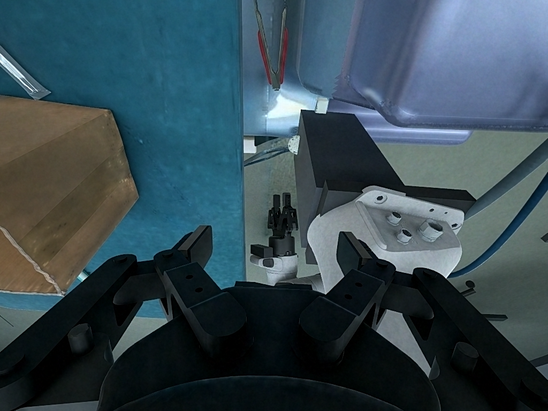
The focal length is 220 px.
1. From where this photo was taken, how far away is the clear plastic tube package at (41, 91)? Tell me briefly.
The camera is 23.2 centimeters from the clear plastic tube package at (41, 91).
2. How much farther into the scene does the point at (26, 101) lie than the point at (424, 81)? Tell me briefly.
Just about 3.6 centimeters.
3. Between the point at (271, 344) and the point at (322, 114), which is at greater depth? Tell me briefly.
I think the point at (322, 114).
4. What's the camera's distance to the point at (522, 220)? Tell me briefly.
I'd say 24.6 centimeters.
5. how far between the point at (26, 101) and the clear plastic tube package at (41, 91)
Tell me briefly.
Straight line: 2.2 centimeters.
6. How far is the point at (525, 96) located from the point at (77, 188)? Tell me briefly.
I get 43.1 centimeters.
7. Quick one: depth of the point at (77, 188)? Tell me briefly.
The camera is 21.5 centimeters from the point at (77, 188).
